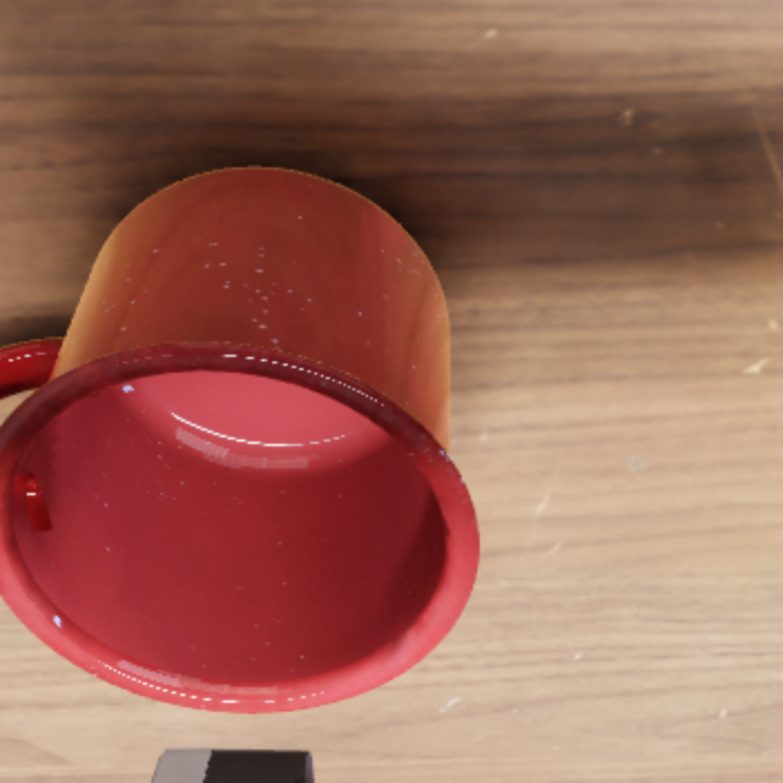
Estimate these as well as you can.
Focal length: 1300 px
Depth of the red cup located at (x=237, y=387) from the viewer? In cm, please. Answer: 31.1 centimetres, roughly.
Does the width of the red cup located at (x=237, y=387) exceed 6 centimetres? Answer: yes
